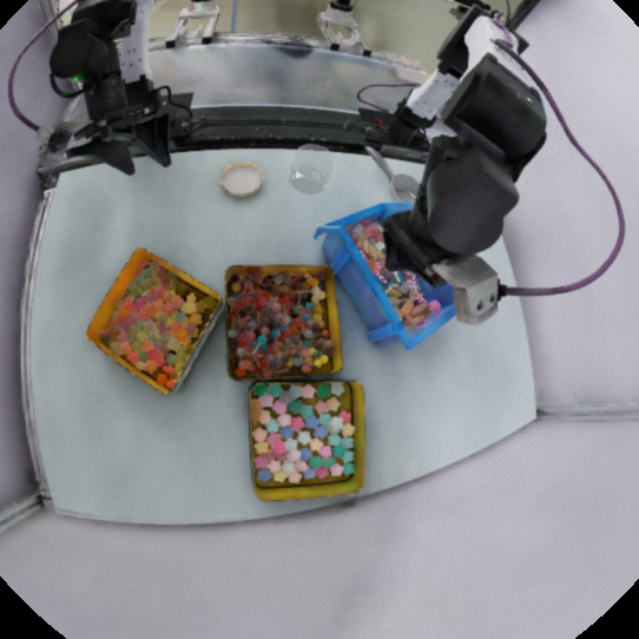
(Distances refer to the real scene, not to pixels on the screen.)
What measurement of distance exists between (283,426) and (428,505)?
0.888ft

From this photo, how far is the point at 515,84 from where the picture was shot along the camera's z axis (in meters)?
0.140

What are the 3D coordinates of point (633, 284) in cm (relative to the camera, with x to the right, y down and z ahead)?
(64.4, -5.7, 33.8)

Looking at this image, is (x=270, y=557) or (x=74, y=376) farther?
(x=74, y=376)

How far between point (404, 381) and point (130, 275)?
0.510m

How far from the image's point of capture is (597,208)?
39.4cm

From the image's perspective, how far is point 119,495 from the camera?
34.4 centimetres

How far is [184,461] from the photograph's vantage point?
1.278 ft

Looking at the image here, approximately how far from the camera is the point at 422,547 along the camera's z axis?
0.895 ft

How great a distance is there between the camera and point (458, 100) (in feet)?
0.533

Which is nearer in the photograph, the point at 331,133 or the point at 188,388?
the point at 188,388

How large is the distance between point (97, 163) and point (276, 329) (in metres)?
0.566

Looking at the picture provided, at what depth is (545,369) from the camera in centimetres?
59.6

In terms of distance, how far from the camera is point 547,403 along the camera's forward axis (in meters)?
0.584

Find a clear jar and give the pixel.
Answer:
(315, 177)

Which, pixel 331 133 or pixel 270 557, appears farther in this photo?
pixel 331 133

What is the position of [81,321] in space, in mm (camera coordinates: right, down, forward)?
(-411, 10, 385)

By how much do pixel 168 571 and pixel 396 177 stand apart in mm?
799
